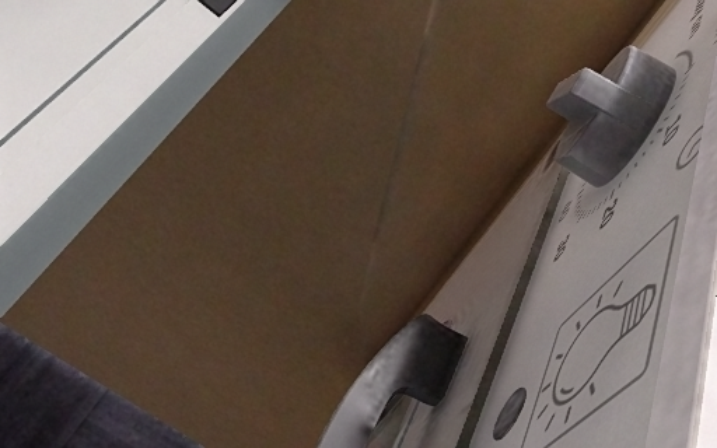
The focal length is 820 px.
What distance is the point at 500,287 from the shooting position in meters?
0.27

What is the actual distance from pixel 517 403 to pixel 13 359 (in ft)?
2.11

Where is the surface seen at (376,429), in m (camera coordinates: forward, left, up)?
(0.382, -0.008, -0.095)

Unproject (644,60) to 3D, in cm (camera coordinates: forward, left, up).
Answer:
(22.0, -7.7, 4.4)

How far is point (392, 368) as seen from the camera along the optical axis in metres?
0.26

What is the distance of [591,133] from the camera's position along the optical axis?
0.22m

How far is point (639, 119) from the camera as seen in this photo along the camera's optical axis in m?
0.21

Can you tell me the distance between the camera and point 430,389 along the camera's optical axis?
25.9cm

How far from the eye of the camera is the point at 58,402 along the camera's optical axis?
717mm

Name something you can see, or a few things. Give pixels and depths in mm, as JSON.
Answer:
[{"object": "oven knob", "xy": [600, 147], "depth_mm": 219}, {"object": "oven door", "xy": [464, 321], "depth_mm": 303}]

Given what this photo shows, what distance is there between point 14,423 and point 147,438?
4.37 inches

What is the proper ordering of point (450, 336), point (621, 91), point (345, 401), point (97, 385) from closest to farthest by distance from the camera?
1. point (621, 91)
2. point (345, 401)
3. point (450, 336)
4. point (97, 385)

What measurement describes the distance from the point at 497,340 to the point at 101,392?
1.908 feet

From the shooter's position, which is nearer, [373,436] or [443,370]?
[443,370]

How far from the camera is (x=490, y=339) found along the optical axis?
242 mm

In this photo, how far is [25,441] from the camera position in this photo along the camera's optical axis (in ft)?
2.26

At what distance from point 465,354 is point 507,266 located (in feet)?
0.12

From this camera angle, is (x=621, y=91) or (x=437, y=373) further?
(x=437, y=373)
